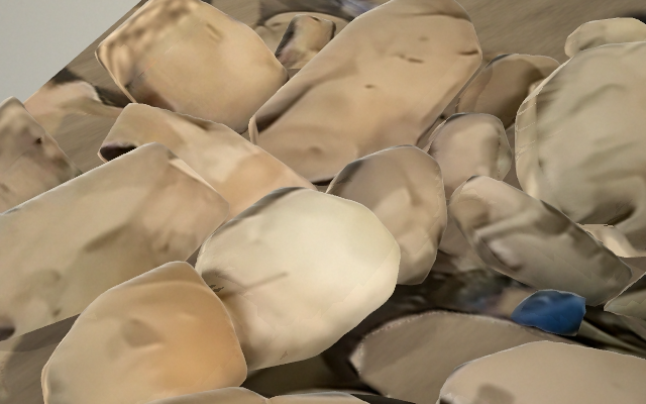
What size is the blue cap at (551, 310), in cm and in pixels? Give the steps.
True size ≈ 4.3 cm
Edges: (518, 304), (583, 316)
Size in the image = √((583 - 518)² + (316 - 304)²) = 66 px
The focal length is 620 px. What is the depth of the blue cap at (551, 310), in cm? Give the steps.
Depth = focal length × true size / size in the image = 620 × 4.3 / 66 = 40.4 cm
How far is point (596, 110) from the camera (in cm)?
45.5
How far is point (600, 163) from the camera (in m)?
0.442
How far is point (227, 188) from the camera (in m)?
0.561
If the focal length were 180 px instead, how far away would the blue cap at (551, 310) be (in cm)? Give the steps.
Depth = focal length × true size / size in the image = 180 × 4.3 / 66 = 11.7 cm
